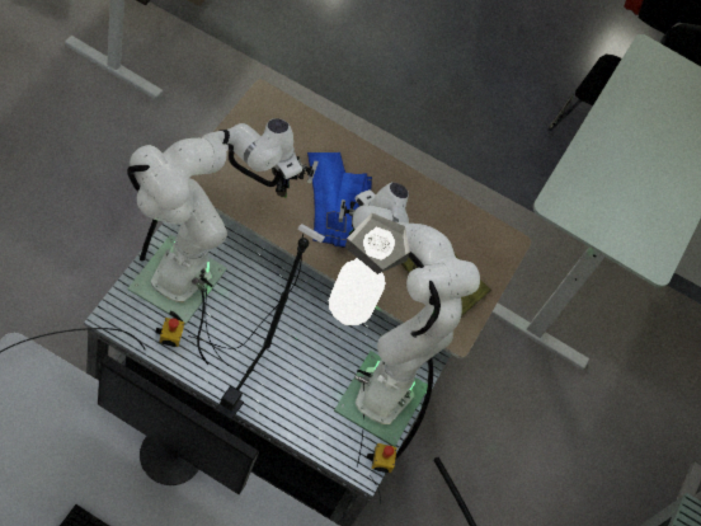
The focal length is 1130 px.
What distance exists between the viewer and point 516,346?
16.319ft

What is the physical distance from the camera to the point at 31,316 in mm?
4546

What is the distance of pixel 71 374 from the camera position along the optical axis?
3.623 metres

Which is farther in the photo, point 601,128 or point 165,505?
point 601,128

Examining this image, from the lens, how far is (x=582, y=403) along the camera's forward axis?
192.92 inches

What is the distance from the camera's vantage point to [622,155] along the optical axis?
448.1 centimetres

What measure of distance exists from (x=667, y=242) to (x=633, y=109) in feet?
2.059

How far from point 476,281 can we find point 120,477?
1.260m

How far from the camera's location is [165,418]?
324.9 cm

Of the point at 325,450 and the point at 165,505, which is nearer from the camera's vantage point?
the point at 165,505

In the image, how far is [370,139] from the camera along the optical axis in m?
5.380

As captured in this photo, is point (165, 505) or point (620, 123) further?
point (620, 123)

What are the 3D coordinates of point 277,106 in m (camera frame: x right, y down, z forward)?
(-0.274, -0.588, 4.226)

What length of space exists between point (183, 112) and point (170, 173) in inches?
77.53

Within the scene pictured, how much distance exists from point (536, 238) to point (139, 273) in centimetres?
212.8

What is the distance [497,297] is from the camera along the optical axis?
13.140 ft

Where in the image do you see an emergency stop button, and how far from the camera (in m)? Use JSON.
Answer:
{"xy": [172, 327], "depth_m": 3.724}

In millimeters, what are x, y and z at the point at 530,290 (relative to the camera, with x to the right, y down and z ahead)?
(817, 124, 5140)
